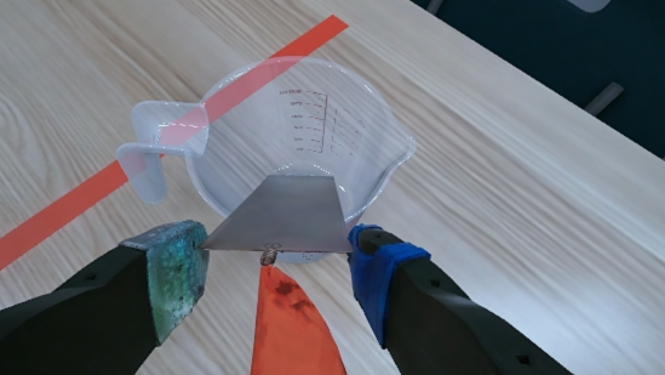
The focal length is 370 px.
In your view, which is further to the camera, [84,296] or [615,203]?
[615,203]

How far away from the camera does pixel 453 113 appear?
0.285 metres

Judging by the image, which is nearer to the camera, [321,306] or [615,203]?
[321,306]

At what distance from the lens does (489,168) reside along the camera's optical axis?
26.5cm

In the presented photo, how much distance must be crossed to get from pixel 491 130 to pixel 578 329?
140mm

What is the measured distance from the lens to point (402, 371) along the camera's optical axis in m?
0.092

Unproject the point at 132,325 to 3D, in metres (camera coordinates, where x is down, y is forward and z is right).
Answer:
(0.033, 0.087, -0.048)

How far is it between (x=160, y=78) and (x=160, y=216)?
4.69 inches

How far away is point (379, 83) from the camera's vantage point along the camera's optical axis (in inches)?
11.65

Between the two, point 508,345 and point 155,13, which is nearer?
point 508,345

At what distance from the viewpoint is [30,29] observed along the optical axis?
30.7 centimetres

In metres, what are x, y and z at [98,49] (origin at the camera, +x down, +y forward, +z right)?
(-0.113, 0.300, -0.192)

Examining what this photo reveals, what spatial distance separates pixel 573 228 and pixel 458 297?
0.714 ft

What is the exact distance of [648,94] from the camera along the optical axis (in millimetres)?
458

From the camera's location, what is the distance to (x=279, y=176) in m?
0.244

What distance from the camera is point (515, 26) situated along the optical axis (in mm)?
545
